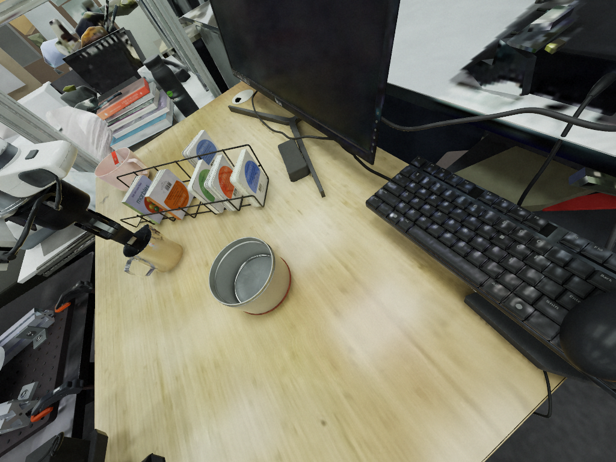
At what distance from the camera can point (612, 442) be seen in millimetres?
657

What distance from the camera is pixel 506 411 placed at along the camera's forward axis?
245 millimetres

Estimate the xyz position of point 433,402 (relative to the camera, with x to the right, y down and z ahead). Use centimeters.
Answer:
(15.5, 21.2, 26.5)

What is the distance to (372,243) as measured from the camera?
0.39 metres

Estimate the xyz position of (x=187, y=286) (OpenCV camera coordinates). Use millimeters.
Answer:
(-257, 119, 458)

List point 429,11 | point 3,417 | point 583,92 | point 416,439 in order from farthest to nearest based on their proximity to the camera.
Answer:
point 429,11 > point 3,417 > point 583,92 > point 416,439

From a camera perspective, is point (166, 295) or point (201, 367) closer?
point (201, 367)

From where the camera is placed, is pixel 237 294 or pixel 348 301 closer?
pixel 348 301

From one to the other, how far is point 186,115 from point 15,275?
1439mm

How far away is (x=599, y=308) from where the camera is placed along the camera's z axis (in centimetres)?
19.5

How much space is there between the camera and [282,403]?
0.31 meters

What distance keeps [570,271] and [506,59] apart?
332mm

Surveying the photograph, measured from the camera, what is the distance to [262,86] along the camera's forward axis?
0.63 meters

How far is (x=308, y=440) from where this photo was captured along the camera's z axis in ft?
0.92

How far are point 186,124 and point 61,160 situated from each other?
0.69 metres

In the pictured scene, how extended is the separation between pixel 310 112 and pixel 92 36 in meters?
1.57

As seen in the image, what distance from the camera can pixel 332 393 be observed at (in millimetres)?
297
